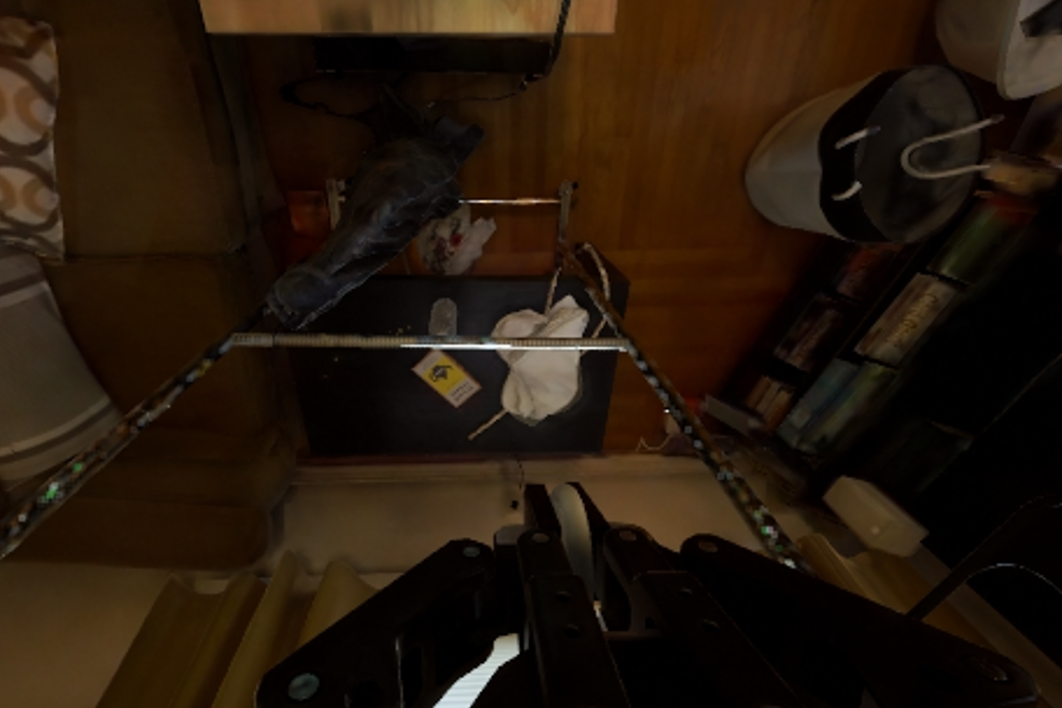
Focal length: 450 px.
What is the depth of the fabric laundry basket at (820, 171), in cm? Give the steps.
Real size ≈ 44.9 cm
Edge pixels: (848, 84), (908, 244)
Size in pixels = sqrt((908 - 848)^2 + (244 - 84)^2) = 171 px
Distance = focal length * real size / size in pixels = 450 * 44.9 / 171 = 118.2 cm
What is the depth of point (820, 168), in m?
1.17
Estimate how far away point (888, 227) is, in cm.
129.9
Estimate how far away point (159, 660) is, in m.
1.13
